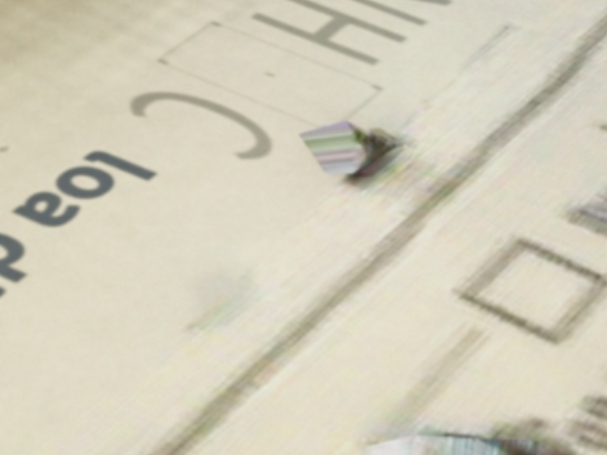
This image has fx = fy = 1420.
Question: Measure the straight-line distance from the spot at pixel <308, 134> to the spot at pixel <451, 448>. Measure in centimetres. Digits only.
Answer: 10.2

Question: In this picture, how far from the camera is the spot at pixel <323, 139>? Measure in centimetres. Digits only.
Answer: 33.4

Question: Q: distance between the spot at pixel <378, 142> and the spot at pixel <323, 139>? Measure in centimetres. Digits only.
Answer: 1.3

